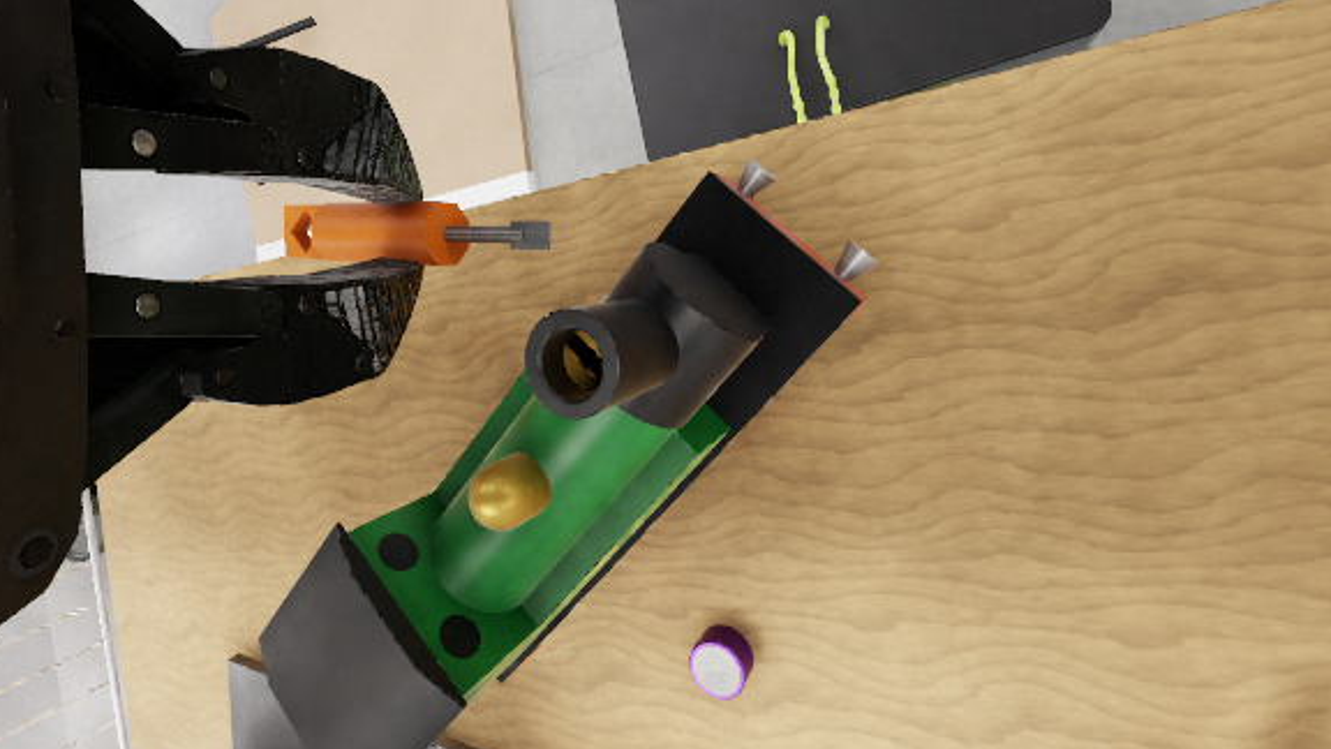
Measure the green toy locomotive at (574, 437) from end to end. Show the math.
Real span ~ 14.1 cm
Edges: (293, 728), (727, 280)
Span in pixels = sqrt((727 - 293)**2 + (728 - 280)**2) = 624 px
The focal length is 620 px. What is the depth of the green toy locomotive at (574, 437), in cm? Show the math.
Distance from the camera = focal length * real span / span in pixels = 620 * 14.1 / 624 = 14.0 cm
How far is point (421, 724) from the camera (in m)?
0.128
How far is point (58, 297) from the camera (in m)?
0.063
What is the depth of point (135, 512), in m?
0.344
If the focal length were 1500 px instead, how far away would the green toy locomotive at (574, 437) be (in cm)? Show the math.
Distance from the camera = focal length * real span / span in pixels = 1500 * 14.1 / 624 = 33.9 cm
